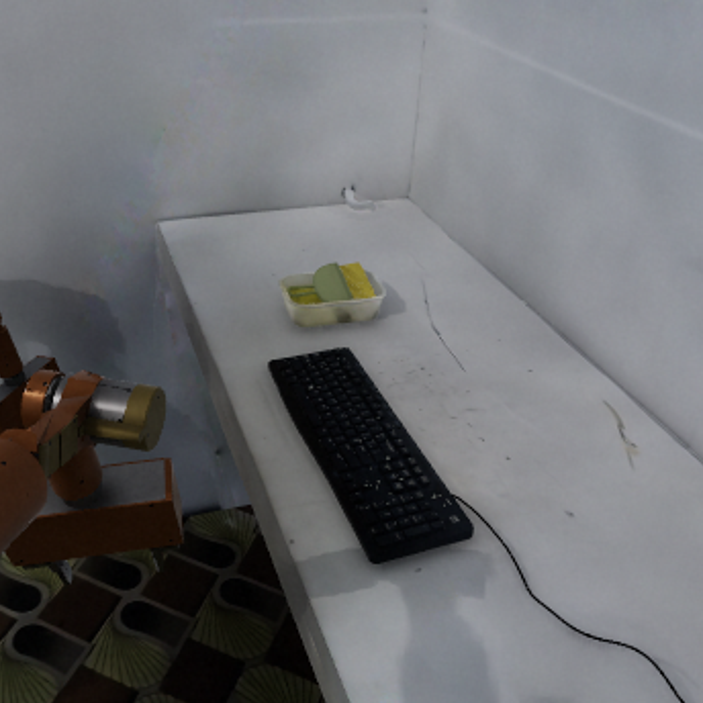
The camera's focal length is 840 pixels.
**Question:** From where the camera is, is the spot at pixel 434,526 the more distant one compared to the black keyboard located at 340,391?
**Answer:** no

**Question:** Distance of the pale green hand brush located at 334,278 from the lens in meters?
**Answer:** 1.516 meters

**Question:** I need to know: is the spot at pixel 618,550 over 0.73 meters from the camera?
**Answer:** yes

**Question:** What's the distance from my viewpoint to the spot at pixel 354,499 in meters?
**Answer:** 1.079 meters

**Question:** How far away from the viewer does the spot at pixel 152,401 sit in meters?
**Answer:** 0.602 meters

**Question:** From where the camera sits, does the spot at pixel 334,354 lie nearer than the spot at pixel 344,473?
**Answer:** no

**Question:** What is the depth value of the spot at pixel 15,634 in meters?
**Answer:** 1.953 meters

**Question:** In three-dimensional space, how far apart are the pale green hand brush located at 334,278 and the black keyboard located at 340,391 in meters?
**Answer:** 0.308 meters

